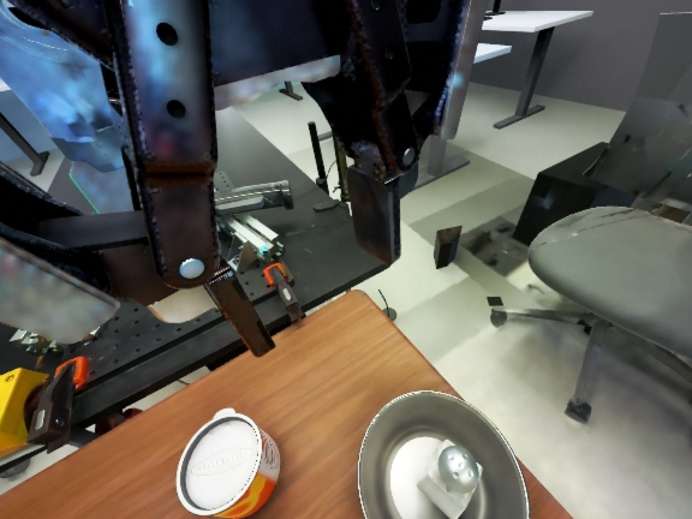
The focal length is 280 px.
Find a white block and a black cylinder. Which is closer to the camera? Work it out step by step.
White block: at (451, 489), depth ≈ 19.0 cm
Black cylinder: at (256, 192), depth ≈ 46.2 cm
Comparison: 19.0 < 46.2
Closer: white block
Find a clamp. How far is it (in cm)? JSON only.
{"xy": [296, 314], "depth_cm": 35.8}
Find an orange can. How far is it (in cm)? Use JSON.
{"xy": [270, 454], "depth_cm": 23.9}
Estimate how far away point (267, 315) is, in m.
0.389
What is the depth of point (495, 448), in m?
0.224
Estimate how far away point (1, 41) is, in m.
0.307
